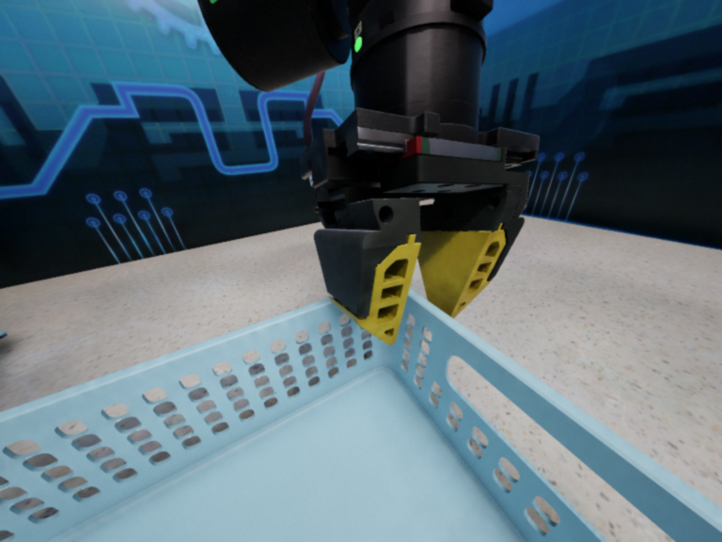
- sensor-to-light blue plastic basket at (310, 463) distance: 13 cm
- sensor-to-point (560, 512) distance: 8 cm
- sensor-to-point (145, 303) distance: 30 cm
- sensor-to-point (590, 132) distance: 45 cm
- sensor-to-point (50, 205) distance: 37 cm
- sensor-to-point (7, 527) distance: 10 cm
- depth to point (303, 258): 40 cm
